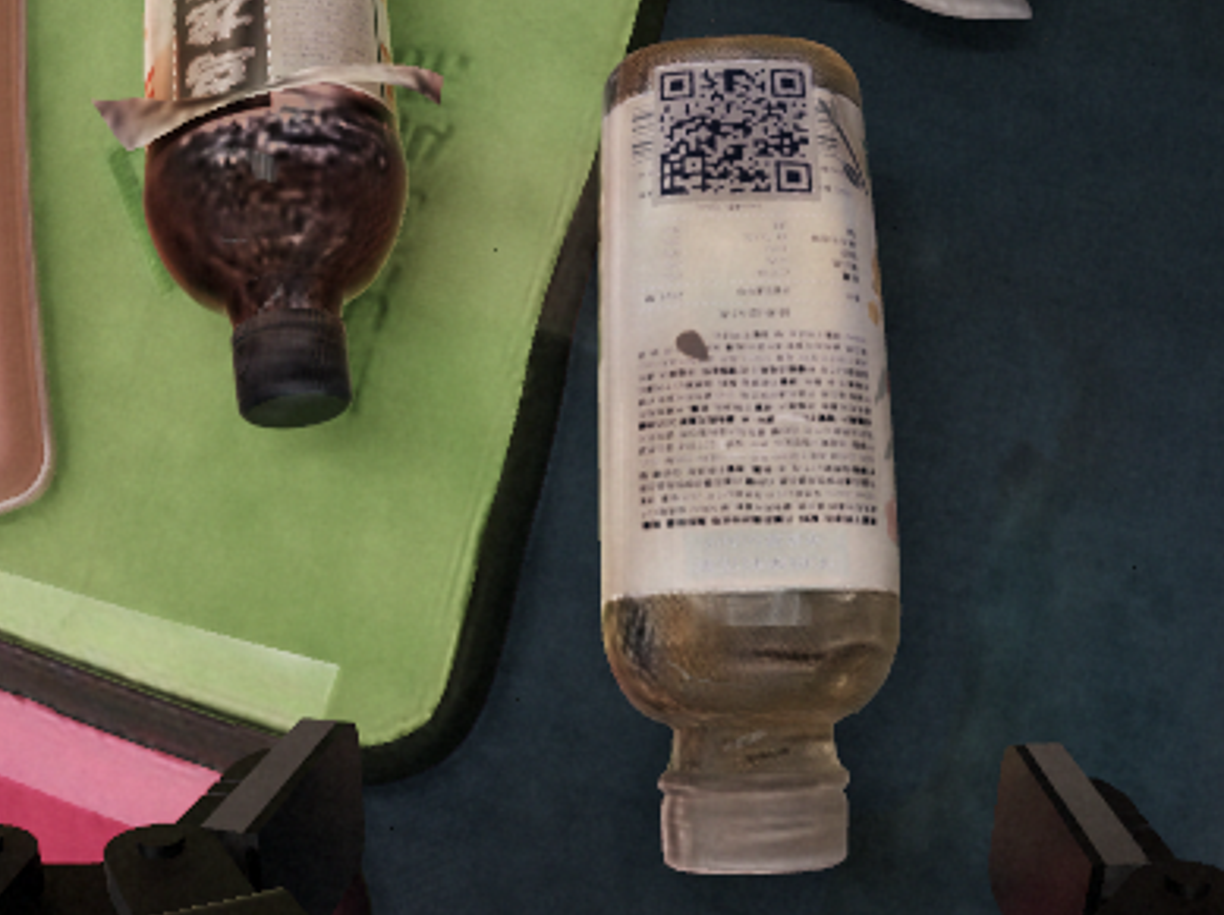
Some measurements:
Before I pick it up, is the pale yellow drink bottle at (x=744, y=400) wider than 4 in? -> No
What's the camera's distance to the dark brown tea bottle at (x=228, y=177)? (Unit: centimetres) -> 23.7
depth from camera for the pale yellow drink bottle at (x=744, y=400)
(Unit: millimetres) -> 221
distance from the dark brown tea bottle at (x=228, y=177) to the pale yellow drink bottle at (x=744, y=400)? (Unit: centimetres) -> 12.3
